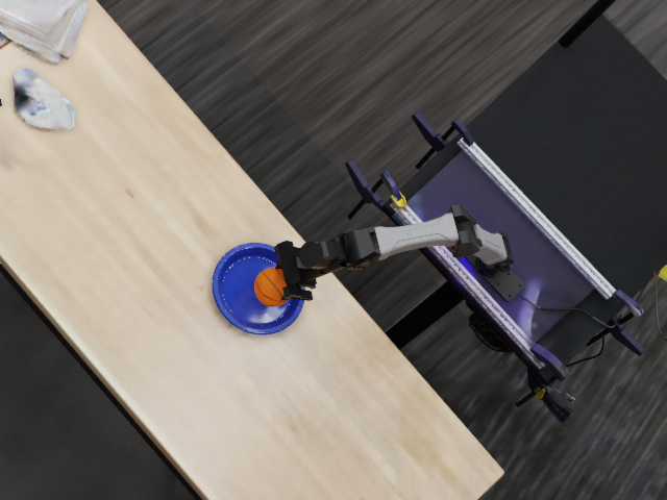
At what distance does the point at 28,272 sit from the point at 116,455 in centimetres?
109.8

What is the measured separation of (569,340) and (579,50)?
0.784 metres

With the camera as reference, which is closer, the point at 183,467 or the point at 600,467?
the point at 183,467

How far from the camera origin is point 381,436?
4.337 metres

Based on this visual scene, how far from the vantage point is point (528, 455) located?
5.537m

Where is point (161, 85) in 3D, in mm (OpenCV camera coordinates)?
(-408, -388, 4445)

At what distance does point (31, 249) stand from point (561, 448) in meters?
2.005

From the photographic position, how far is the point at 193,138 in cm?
442.9

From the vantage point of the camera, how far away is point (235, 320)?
4.289m

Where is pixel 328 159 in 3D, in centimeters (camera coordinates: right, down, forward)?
(-1.4, -27.1, 564.8)

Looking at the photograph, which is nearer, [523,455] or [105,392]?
[105,392]

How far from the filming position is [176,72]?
558.9cm

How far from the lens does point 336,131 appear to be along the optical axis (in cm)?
568.8

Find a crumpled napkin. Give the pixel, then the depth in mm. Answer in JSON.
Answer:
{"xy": [55, 110], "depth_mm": 4305}

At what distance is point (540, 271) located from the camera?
4595mm

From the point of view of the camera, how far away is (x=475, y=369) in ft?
18.287

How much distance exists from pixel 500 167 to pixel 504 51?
135.3 cm

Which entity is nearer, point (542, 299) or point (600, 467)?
point (542, 299)
